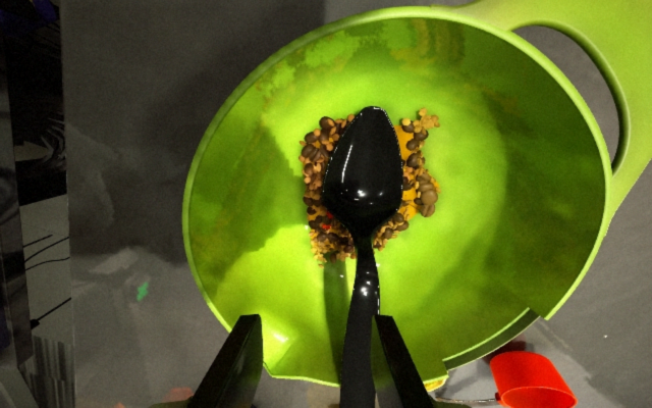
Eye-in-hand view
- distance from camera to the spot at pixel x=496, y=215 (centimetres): 14.1
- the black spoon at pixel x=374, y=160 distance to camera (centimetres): 15.0
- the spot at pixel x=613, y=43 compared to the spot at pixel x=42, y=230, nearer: spot at pixel x=613, y=43
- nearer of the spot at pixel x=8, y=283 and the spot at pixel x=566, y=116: spot at pixel x=566, y=116
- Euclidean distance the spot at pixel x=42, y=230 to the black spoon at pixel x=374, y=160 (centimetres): 199.2
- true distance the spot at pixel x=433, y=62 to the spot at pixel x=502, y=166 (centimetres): 7.7
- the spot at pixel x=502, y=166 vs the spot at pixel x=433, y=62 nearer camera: spot at pixel x=433, y=62
